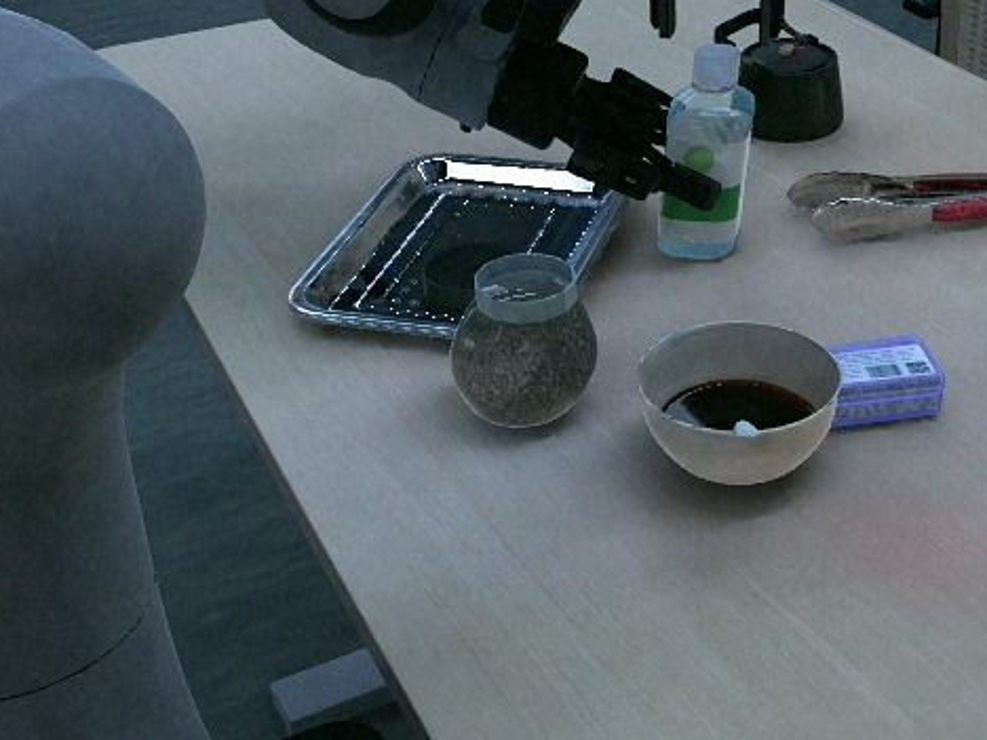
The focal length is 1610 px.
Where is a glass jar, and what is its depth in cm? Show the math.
Location: (532, 298)
Endpoints: (500, 425), (556, 257)
Apparent span = √((556 − 500)² + (425 − 257)²) = 177 px
Physical span ≈ 10.8 cm
Depth = focal length × physical span / apparent span = 1610 × 10.8 / 177 = 98.2 cm
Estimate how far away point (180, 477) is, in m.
2.14
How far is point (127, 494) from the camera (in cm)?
59.3
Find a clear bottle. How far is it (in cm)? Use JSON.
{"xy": [701, 112], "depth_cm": 109.8}
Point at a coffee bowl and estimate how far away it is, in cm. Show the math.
Location: (688, 403)
Endpoints: (634, 376), (830, 425)
Apparent span = √((830 − 634)² + (425 − 376)²) = 202 px
Physical span ≈ 11.6 cm
Depth = focal length × physical span / apparent span = 1610 × 11.6 / 202 = 92.5 cm
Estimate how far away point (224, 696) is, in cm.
178.9
